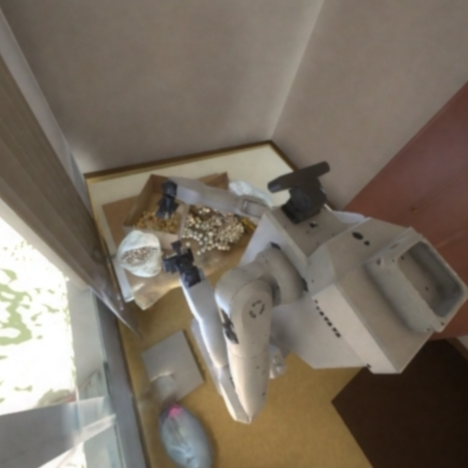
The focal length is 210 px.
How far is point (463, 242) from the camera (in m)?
1.27
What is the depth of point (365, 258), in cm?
41.0
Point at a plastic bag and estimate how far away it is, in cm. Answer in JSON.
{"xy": [155, 261], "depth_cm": 101.1}
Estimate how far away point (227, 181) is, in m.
1.47
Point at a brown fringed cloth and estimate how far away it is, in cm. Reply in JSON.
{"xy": [219, 256], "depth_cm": 120.2}
